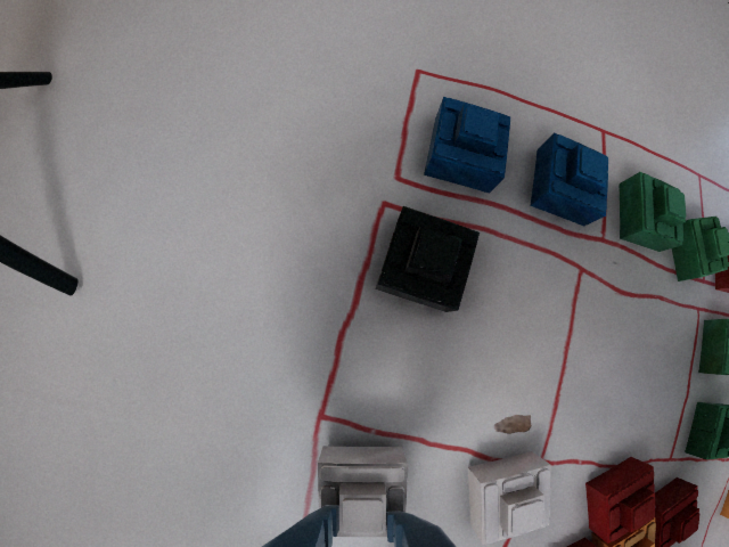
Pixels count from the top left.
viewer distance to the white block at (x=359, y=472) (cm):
12
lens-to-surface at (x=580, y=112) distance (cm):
17
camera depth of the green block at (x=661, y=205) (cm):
14
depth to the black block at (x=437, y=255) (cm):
13
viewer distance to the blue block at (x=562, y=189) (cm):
14
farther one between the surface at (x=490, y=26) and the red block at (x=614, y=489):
surface at (x=490, y=26)
